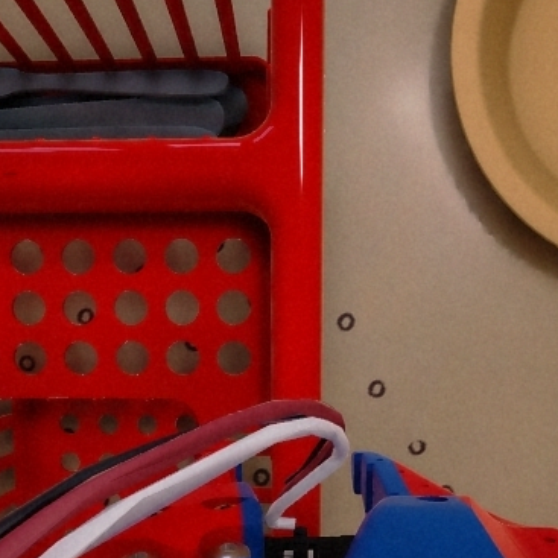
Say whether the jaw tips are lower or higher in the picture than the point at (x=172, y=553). higher
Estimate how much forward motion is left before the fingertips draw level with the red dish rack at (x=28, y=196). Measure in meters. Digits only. 0.005
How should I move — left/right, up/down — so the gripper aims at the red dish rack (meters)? 0.076 left and 0.074 up
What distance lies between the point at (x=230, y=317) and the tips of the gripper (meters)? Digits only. 0.082
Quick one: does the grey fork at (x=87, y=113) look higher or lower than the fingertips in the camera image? higher
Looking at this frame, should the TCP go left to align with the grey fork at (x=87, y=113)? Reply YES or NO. YES
